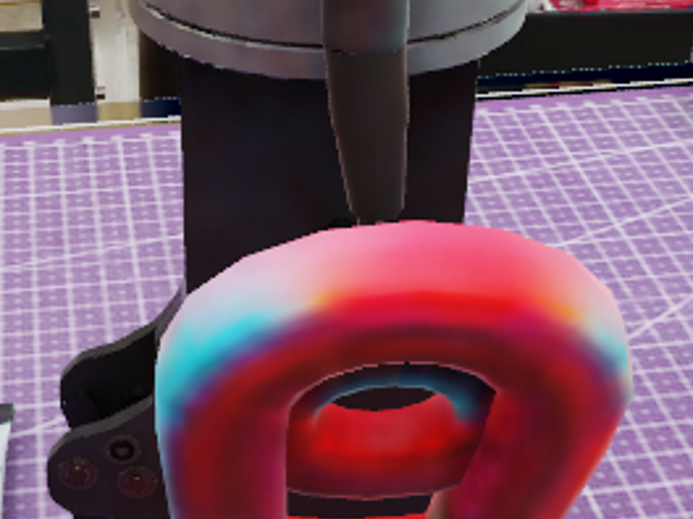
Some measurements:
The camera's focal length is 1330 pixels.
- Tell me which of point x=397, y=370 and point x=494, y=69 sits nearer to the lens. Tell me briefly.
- Closer: point x=397, y=370
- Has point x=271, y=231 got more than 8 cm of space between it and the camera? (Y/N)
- Y
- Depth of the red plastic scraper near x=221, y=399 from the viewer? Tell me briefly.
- It's about 9.9 cm away.
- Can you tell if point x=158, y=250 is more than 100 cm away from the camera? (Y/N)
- N
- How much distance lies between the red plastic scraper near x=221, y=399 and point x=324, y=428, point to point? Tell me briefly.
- Best guess: 1.5 cm.
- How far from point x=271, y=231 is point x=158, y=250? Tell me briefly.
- About 20.5 cm, straight-line.
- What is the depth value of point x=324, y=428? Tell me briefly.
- Maybe 11.1 cm.
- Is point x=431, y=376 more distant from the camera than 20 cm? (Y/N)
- N
